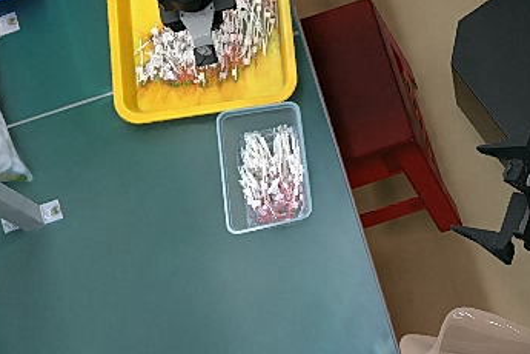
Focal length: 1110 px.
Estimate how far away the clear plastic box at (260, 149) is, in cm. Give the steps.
Real size ~ 17.6 cm
Endpoints: (255, 106), (271, 229)
Apparent size = sqrt((271 - 255)**2 + (229 - 106)**2) = 124 px
Distance from the camera = focal length * real size / apparent size = 1110 * 17.6 / 124 = 157.5 cm
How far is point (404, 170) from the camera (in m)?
1.96
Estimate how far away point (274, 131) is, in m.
1.57
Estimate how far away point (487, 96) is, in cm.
208.5
